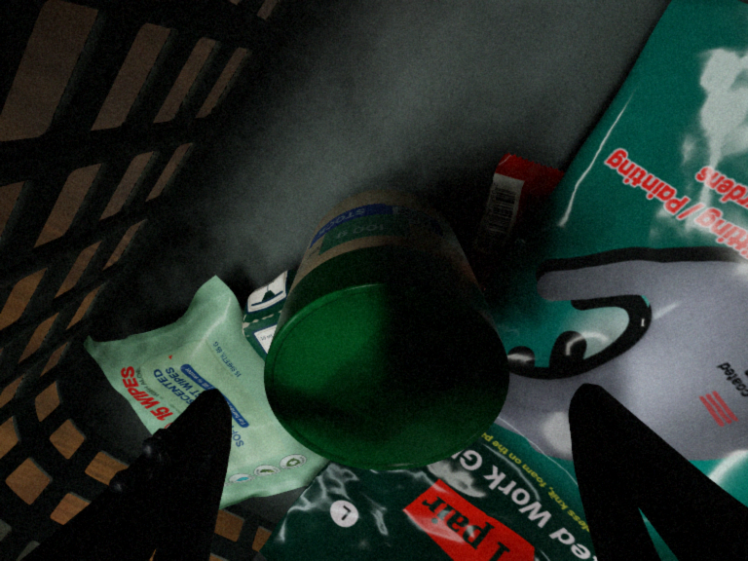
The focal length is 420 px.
In the gripper's forward direction, the gap from the tips to the point at [98, 186] measures 3 centimeters.
Considering the point at [387, 378] and the point at [403, 500], the one nearest the gripper tips turns out to be the point at [387, 378].
Compared with the jaws, the point at [98, 186] is off to the left.
